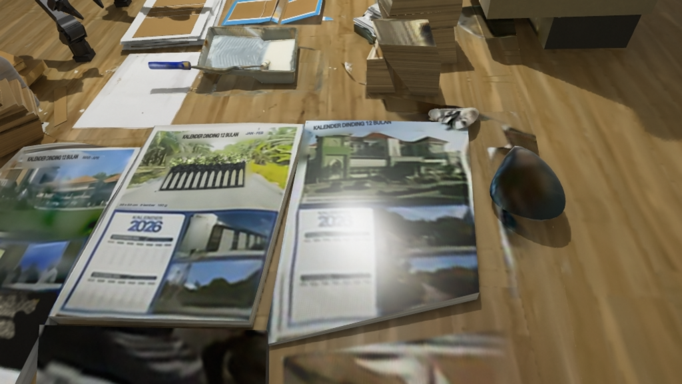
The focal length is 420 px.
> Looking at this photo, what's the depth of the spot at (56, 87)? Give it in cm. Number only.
160.3
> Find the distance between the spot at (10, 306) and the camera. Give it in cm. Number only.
94.0
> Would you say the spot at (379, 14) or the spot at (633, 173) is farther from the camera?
spot at (379, 14)
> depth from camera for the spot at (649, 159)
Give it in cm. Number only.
114.8
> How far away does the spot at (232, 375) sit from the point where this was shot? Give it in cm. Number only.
80.3
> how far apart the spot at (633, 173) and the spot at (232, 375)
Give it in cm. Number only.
111.4
